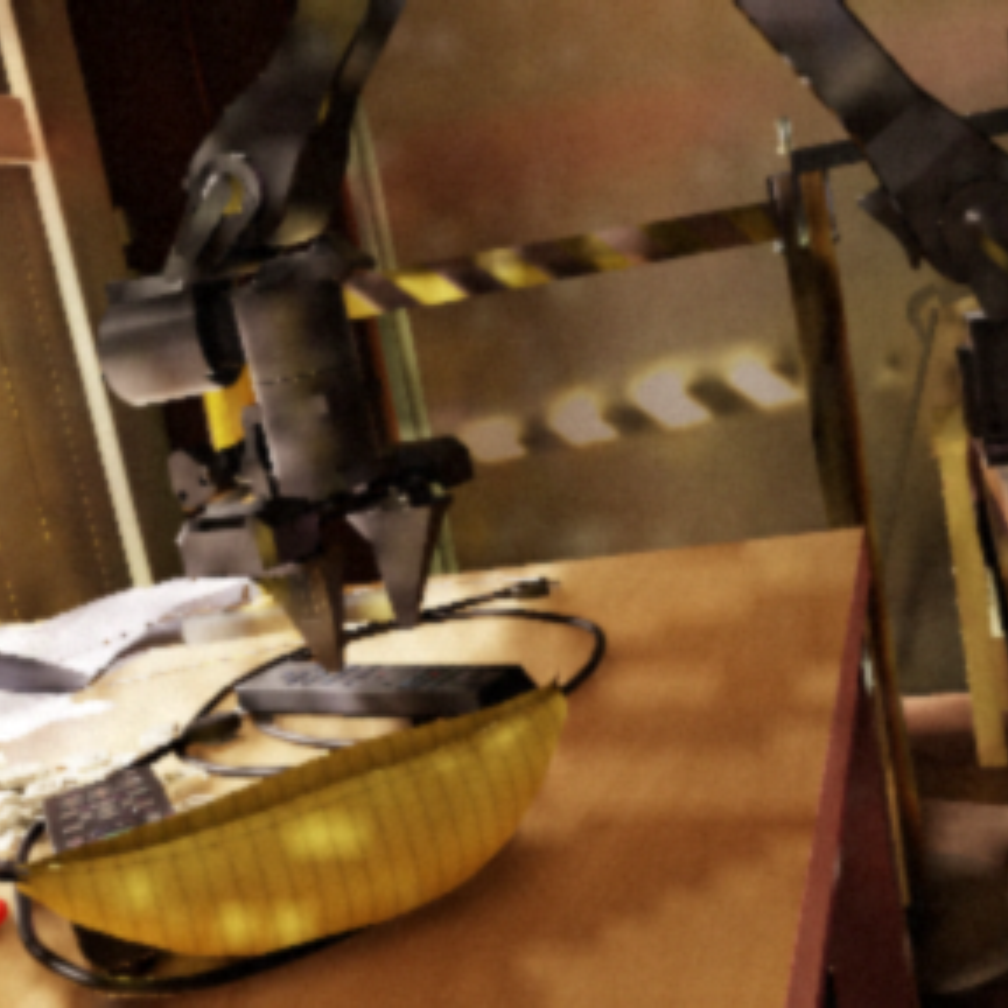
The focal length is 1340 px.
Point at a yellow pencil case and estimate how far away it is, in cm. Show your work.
Position in the image: (278, 883)
Opposite edges: (243, 788), (286, 947)
Size in pixels = sqrt((286 - 243)^2 + (947 - 788)^2) = 165 px
True size ≈ 6.0 cm
Depth = focal length * true size / size in pixels = 1340 * 6.0 / 165 = 48.7 cm
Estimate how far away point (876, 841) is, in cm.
95.4
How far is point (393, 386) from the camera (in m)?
2.62
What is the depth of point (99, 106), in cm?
177.5
